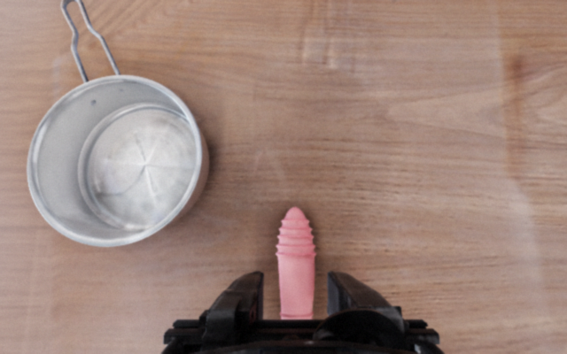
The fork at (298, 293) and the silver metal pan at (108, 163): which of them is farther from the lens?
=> The silver metal pan
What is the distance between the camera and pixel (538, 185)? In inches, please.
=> Roughly 5.8 inches
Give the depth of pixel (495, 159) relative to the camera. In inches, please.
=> Roughly 5.9 inches
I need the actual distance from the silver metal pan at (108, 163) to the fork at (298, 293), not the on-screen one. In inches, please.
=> Roughly 6.1 inches
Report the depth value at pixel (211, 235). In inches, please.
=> Roughly 5.7 inches
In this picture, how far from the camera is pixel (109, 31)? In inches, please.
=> Roughly 6.5 inches
